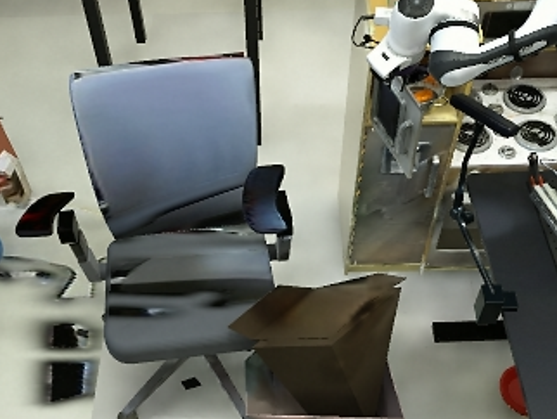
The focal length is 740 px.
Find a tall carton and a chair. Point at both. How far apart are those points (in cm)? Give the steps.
Tall carton: pixel (332, 374), depth: about 204.1 cm
Chair: pixel (182, 167), depth: about 200.8 cm
Difference in the image plane: about 70.6 cm
Depth difference = 204.1 - 200.8 = 3.3 cm
Distance = sqrt(difference in the image plane^2 + depth difference^2) = sqrt(70.6^2 + 3.3^2) = 70.7 cm
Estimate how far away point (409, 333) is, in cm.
254.6
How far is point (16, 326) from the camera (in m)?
2.633
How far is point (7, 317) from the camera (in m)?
2.656
